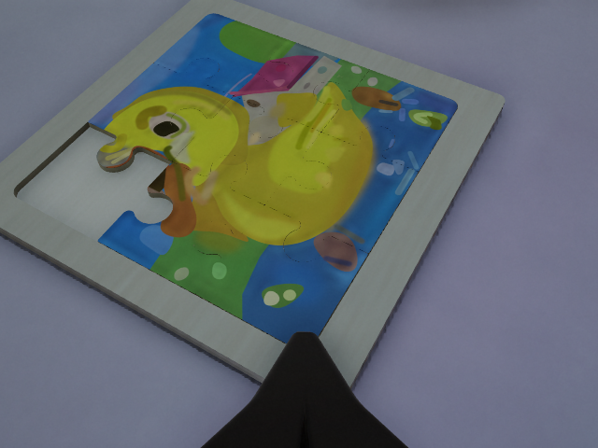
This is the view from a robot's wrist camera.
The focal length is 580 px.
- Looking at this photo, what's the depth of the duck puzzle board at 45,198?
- ~0.150 m
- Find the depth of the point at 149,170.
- ~0.155 m
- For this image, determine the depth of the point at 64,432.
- ~0.118 m
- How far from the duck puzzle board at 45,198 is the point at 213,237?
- ~0.047 m
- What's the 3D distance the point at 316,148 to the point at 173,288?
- ~0.054 m
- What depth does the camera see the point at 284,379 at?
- ~0.087 m
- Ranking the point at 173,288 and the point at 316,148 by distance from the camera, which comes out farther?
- the point at 316,148
